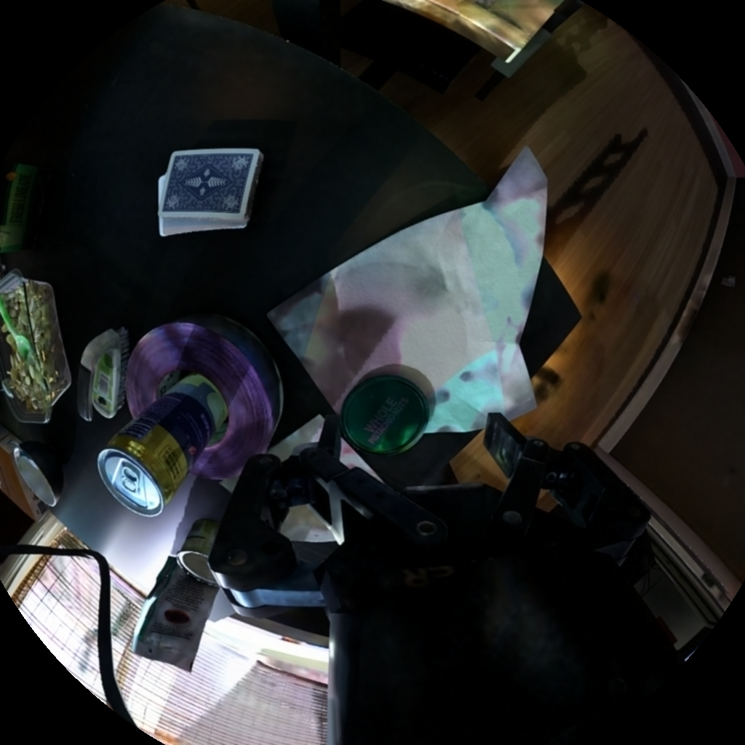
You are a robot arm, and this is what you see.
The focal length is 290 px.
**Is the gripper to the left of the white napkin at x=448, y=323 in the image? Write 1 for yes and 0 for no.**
1

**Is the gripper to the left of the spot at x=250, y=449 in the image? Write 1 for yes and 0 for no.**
0

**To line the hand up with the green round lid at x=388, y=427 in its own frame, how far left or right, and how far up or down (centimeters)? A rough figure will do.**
1 centimeter to the left and 6 centimeters down.

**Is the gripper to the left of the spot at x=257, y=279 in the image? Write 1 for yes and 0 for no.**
0

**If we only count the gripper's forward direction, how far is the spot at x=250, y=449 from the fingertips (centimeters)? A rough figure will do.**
Roughly 6 centimeters.

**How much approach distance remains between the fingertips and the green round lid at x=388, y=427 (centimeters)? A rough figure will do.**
Roughly 10 centimeters.

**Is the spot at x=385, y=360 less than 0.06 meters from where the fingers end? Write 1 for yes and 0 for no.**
0

